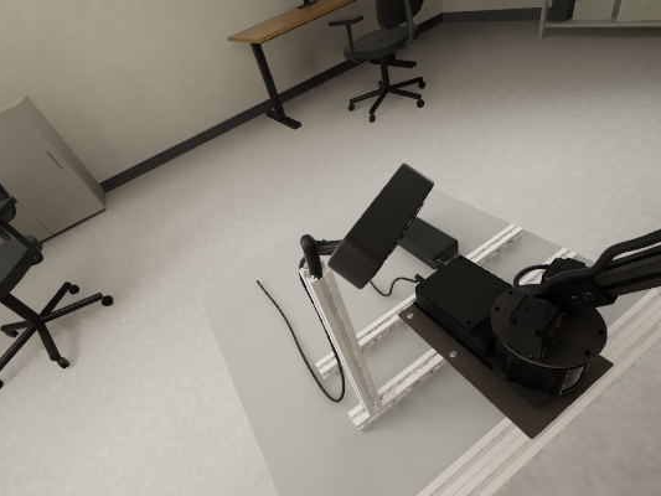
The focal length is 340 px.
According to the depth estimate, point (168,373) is 139 cm from the camera.
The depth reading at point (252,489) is 101 cm.
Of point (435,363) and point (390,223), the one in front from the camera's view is point (390,223).
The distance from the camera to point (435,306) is 45 cm.
